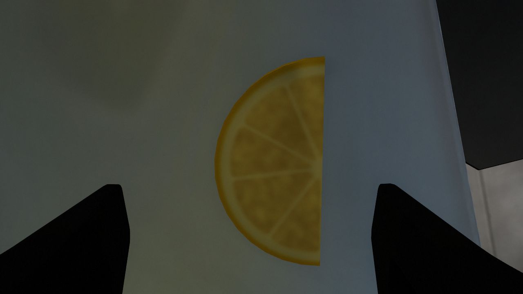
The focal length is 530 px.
Still short of the spot at (116, 39) after the jaws advance 6.4 cm straight ahead?
[A] Yes [B] No
B
Suppose you drive the end effector forward by 1.9 cm. Would you still come up short of the spot at (304, 79)?
[A] No [B] Yes
B
For this frame, decide whether the end effector is aligned with the spot at (304, 79) to within 4 cm.
[A] Yes [B] No
A
gripper has to go left to reach the spot at (116, 39)?
[A] Yes [B] No
A
State the distance between the gripper fingertips and the spot at (39, 173).
[A] 6.5 cm [B] 12.6 cm
A
